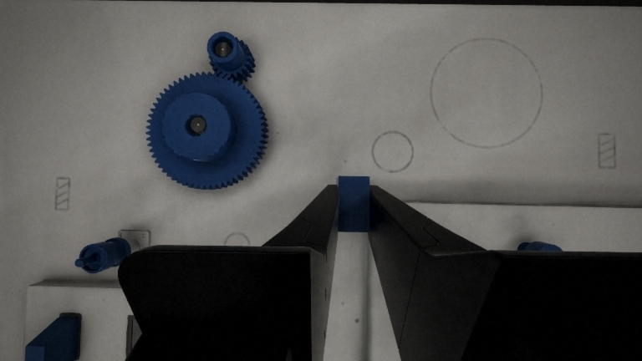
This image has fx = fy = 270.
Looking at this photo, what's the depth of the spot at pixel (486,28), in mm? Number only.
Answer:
151
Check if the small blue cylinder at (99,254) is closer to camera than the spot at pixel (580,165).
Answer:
Yes
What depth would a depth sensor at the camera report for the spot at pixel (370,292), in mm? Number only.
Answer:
138
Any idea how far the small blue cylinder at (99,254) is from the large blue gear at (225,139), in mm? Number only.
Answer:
78
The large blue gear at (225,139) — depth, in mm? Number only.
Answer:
131
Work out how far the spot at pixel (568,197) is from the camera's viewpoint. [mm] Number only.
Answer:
147
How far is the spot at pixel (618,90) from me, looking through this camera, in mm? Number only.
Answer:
149
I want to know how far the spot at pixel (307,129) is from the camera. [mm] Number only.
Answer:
151
